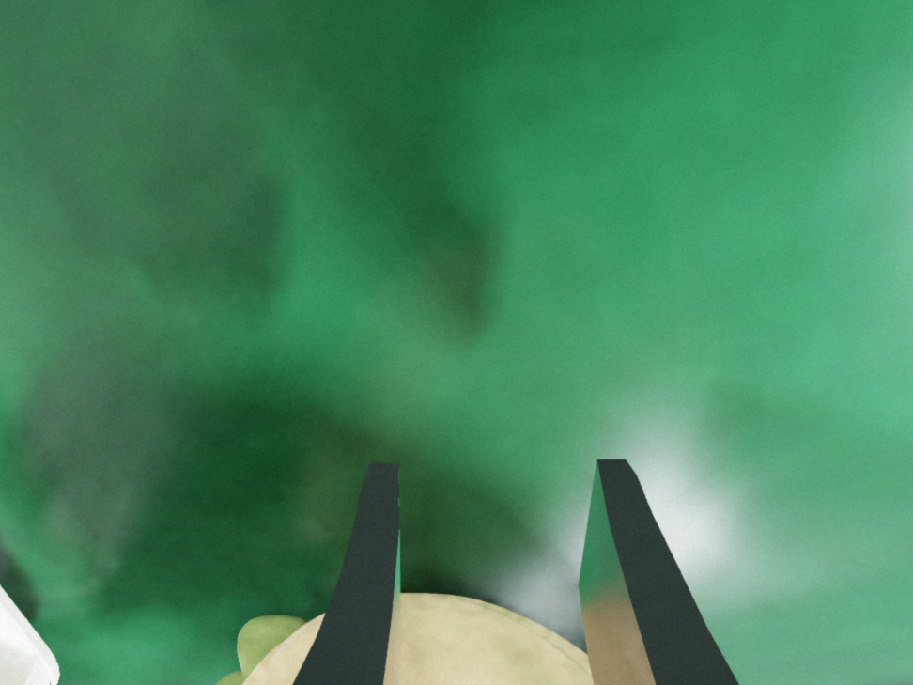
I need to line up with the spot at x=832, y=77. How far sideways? right: 1.3 in
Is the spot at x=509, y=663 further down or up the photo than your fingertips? down
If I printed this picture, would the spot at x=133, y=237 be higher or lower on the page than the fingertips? higher
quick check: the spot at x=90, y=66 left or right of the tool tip left
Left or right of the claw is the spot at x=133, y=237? left
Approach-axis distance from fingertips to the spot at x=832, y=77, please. 0.8 in
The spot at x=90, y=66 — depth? 4.3 in
